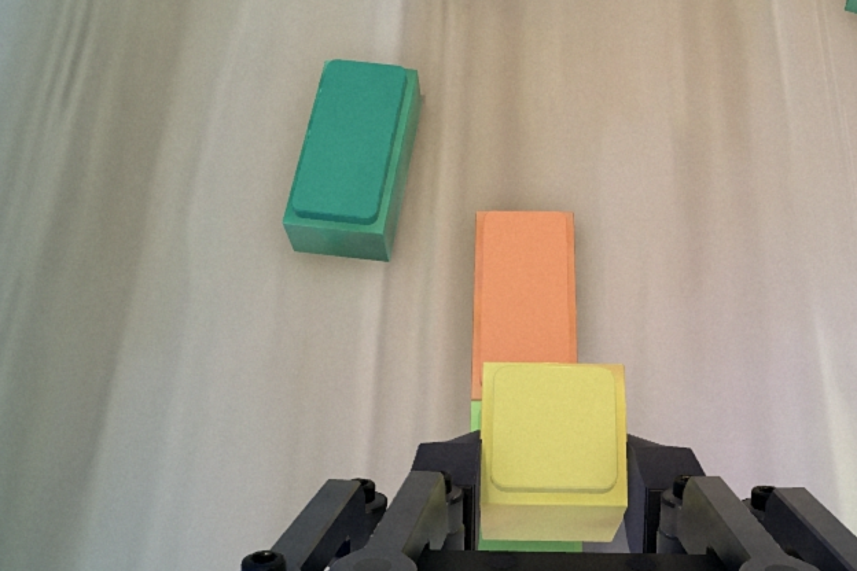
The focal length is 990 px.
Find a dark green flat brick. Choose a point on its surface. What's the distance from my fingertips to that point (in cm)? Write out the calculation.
Where the fingertips would meet: pixel (549, 437), depth ~ 23.7 cm
Dark green flat brick: pixel (341, 148), depth ~ 31.0 cm
Ahead = object depth - fingertip depth = 31.0 - 23.7 = 7.3 cm
Right of the fingertips ~ -6.4 cm
Down from the fingertips ~ -7.7 cm
Total distance = sqrt(ahead**2 + right**2 + down**2) = sqrt(7.3**2 + (-6.4)**2 + (-7.7)**2) = 12.4 cm
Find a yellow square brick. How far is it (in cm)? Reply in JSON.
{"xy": [577, 467], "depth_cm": 20.4}
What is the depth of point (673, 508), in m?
0.17
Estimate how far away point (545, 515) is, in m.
0.21
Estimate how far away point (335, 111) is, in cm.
31.7
